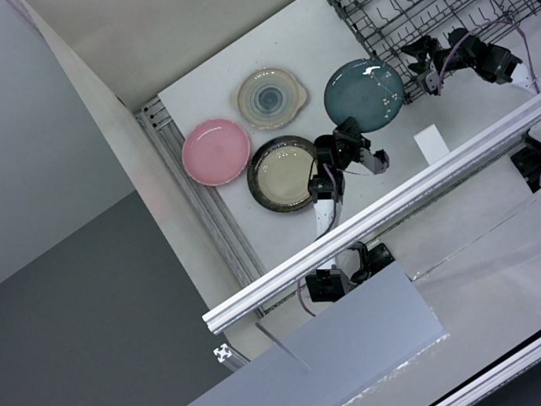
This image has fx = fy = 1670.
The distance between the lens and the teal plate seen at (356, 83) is 4.39 m.
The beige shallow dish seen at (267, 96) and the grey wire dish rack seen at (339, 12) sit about 0.31 m from each other.
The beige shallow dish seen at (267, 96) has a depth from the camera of 4.74 m.
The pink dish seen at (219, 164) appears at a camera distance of 4.72 m.
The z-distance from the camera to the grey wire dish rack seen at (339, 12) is 4.68 m.
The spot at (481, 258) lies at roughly 4.44 m from the camera.
